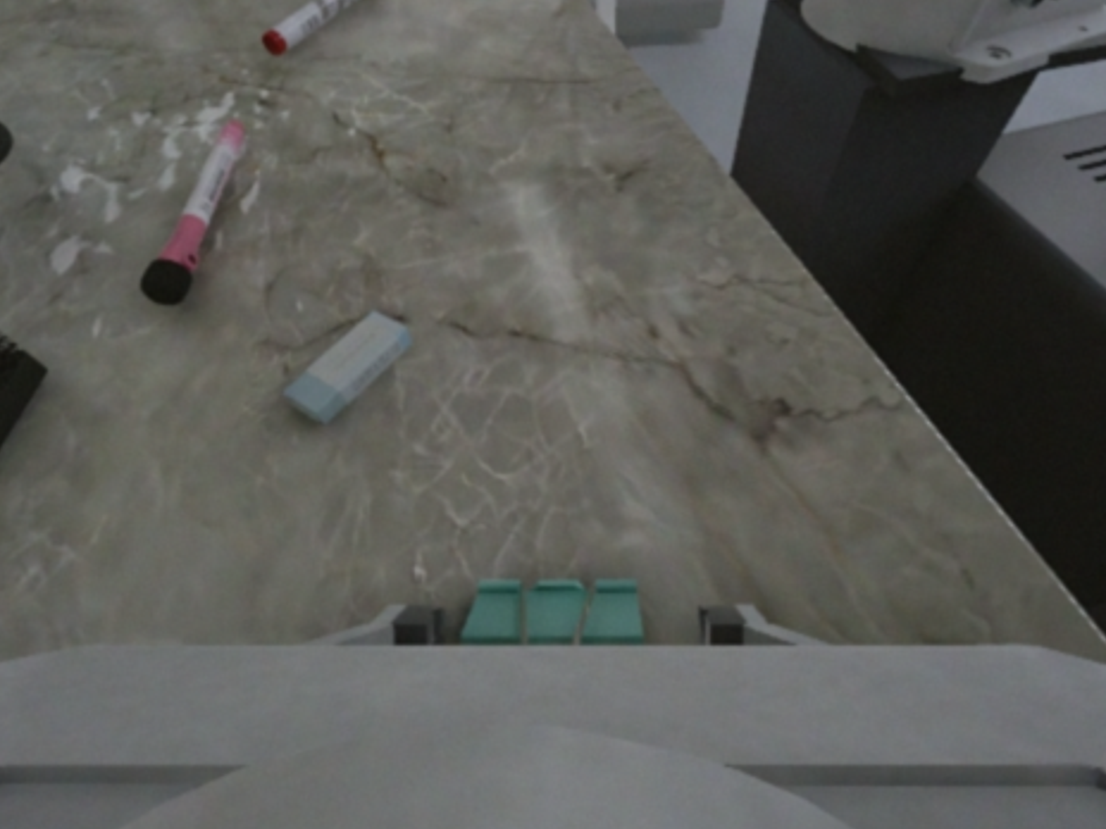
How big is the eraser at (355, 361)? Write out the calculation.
True span ≈ 5.1 cm
Edges: (300, 410), (398, 324)
Span in pixels = sqrt((398 - 300)^2 + (410 - 324)^2) = 130 px
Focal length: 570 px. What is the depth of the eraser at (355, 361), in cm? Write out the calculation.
Distance from the camera = focal length * true span / span in pixels = 570 * 5.1 / 130 = 22.4 cm
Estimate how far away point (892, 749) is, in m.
0.076
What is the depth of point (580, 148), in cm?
32.4
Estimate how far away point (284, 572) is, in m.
0.189
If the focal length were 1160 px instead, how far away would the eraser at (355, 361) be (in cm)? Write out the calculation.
Distance from the camera = focal length * true span / span in pixels = 1160 * 5.1 / 130 = 45.5 cm
